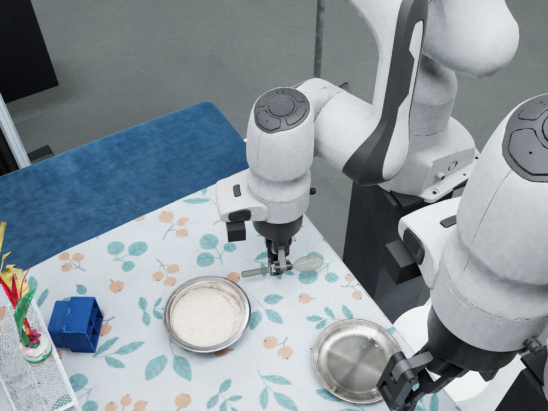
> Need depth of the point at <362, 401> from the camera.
90.0 centimetres
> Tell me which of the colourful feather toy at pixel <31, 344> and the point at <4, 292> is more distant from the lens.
The point at <4, 292>
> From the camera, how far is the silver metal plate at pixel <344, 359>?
95.4 centimetres
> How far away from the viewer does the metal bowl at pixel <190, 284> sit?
100.1 centimetres
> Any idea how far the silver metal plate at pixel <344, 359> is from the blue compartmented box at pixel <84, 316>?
39.9 centimetres
